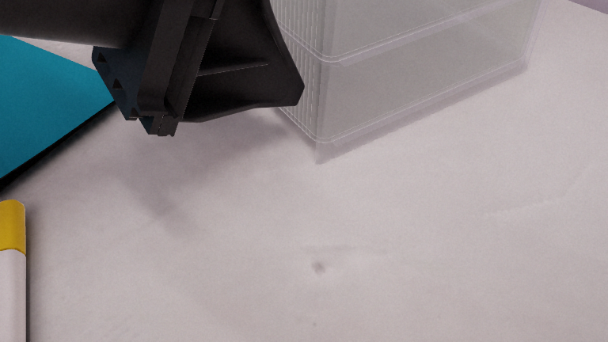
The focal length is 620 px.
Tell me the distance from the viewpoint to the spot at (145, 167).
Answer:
31.3 centimeters
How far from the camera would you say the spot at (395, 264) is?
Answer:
27.4 centimeters
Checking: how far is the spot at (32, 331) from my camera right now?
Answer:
24.3 centimeters
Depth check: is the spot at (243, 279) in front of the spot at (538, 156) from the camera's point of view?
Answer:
Yes
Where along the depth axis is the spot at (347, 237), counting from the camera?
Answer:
28.4 centimeters
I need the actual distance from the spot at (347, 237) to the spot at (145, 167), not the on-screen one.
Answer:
11.0 centimeters
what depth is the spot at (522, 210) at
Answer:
30.1 centimeters
